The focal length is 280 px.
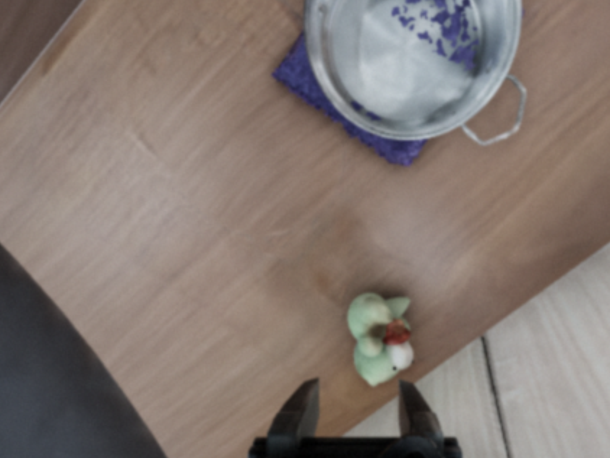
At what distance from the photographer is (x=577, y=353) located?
14.0 cm

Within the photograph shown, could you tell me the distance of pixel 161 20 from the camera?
0.185 meters

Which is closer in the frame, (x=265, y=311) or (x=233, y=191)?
(x=233, y=191)

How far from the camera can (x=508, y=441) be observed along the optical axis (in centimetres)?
14.8

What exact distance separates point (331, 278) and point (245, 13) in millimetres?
182

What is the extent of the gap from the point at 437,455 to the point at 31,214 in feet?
0.976

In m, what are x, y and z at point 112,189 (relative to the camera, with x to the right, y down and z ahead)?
(-0.123, -0.031, 0.231)

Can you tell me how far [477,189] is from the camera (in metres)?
0.171

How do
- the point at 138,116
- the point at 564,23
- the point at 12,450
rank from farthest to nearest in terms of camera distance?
the point at 138,116 → the point at 564,23 → the point at 12,450

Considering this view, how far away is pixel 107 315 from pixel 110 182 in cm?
10.9

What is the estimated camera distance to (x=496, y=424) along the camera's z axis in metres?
0.158

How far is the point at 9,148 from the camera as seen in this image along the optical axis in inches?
9.32

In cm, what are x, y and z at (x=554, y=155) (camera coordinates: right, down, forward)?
(17.1, -5.0, 15.1)

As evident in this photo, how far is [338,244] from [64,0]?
0.242 m

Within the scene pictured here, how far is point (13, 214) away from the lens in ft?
0.836

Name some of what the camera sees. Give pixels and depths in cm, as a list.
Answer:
- light green toy [375,347]: 18.9 cm
- metal pot [353,48]: 15.2 cm

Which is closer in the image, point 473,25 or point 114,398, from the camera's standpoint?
point 114,398

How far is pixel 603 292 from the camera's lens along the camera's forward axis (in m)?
0.146
